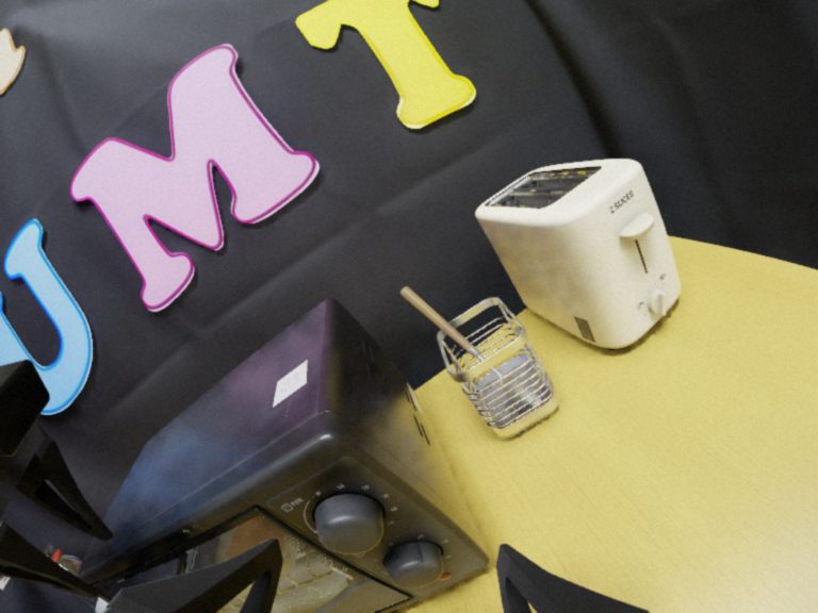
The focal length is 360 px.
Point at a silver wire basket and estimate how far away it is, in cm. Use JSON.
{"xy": [495, 402], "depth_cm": 38.1}
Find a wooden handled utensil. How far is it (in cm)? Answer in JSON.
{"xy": [463, 342], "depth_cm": 36.2}
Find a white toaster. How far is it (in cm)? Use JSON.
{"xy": [582, 251], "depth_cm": 28.2}
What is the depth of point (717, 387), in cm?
22.0
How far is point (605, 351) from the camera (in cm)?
34.6
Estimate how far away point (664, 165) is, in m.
0.673
